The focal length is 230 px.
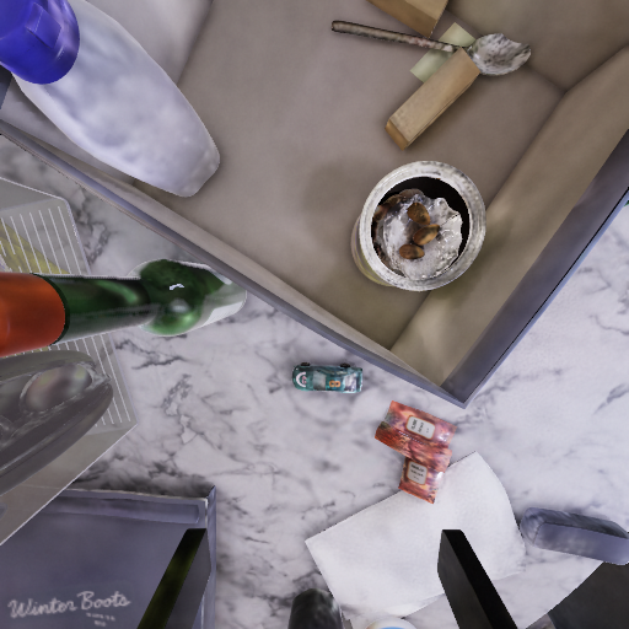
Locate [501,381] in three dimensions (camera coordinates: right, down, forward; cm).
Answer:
(19.4, 6.9, 24.3)

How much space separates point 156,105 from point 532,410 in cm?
40.7

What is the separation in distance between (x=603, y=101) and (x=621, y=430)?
308mm

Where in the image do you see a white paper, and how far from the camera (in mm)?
(467, 500), 256 mm

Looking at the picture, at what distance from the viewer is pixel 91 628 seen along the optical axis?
26.8 cm

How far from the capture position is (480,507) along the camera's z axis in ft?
0.844

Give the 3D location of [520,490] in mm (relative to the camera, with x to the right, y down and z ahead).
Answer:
(228, 195, 260)

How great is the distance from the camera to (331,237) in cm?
22.5

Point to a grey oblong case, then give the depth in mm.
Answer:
[557,527], 244 mm

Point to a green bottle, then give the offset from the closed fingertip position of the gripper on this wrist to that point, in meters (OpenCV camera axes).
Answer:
[192,302], offset (-0.076, -0.092, 0.039)

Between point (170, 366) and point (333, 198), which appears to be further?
point (170, 366)

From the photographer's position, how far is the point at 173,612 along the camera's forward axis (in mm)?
65

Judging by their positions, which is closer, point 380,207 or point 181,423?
point 380,207

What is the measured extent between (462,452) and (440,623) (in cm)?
23.1

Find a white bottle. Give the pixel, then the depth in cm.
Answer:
(116, 96), 12.2 cm

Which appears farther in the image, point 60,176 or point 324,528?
point 324,528

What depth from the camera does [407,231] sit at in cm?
19.0

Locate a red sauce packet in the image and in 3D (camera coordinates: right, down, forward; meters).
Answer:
[430, 482], at (0.124, 0.178, 0.250)

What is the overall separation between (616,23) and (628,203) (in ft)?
0.436

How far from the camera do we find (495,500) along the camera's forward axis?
0.256 meters

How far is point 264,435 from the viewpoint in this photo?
26.0 cm

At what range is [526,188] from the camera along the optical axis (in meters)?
0.179
